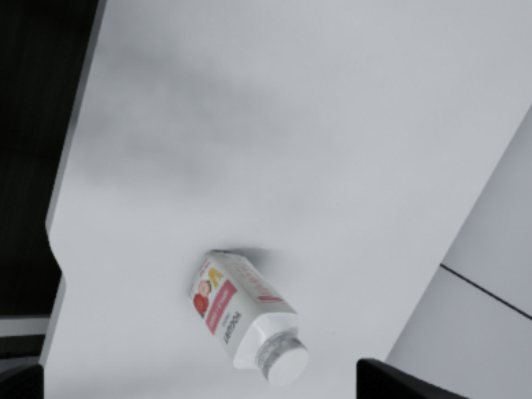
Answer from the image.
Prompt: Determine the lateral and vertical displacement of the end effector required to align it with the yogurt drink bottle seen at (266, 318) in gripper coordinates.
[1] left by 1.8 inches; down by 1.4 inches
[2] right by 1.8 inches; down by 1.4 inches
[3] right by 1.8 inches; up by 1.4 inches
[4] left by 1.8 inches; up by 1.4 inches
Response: [2] right by 1.8 inches; down by 1.4 inches

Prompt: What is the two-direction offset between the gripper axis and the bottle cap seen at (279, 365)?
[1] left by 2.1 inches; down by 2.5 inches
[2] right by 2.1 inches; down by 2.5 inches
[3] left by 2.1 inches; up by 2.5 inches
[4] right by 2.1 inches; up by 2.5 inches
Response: [2] right by 2.1 inches; down by 2.5 inches

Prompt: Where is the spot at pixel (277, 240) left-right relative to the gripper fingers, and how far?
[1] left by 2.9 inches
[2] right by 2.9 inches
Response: [2] right by 2.9 inches

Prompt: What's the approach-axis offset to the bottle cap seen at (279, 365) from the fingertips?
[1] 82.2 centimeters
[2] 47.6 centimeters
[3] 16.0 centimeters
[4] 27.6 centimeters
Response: [3] 16.0 centimeters

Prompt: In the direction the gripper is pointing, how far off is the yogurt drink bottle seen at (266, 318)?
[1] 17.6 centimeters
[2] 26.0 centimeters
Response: [1] 17.6 centimeters

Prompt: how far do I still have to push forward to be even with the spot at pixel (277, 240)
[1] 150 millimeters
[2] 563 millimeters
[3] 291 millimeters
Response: [3] 291 millimeters

